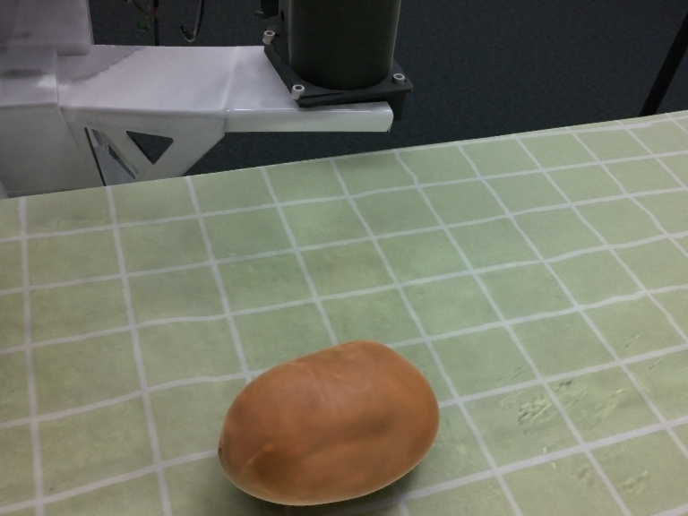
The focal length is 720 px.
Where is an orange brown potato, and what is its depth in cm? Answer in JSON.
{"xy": [297, 406], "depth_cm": 26.2}
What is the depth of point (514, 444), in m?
0.33
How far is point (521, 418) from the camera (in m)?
0.34
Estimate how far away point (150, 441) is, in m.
0.31
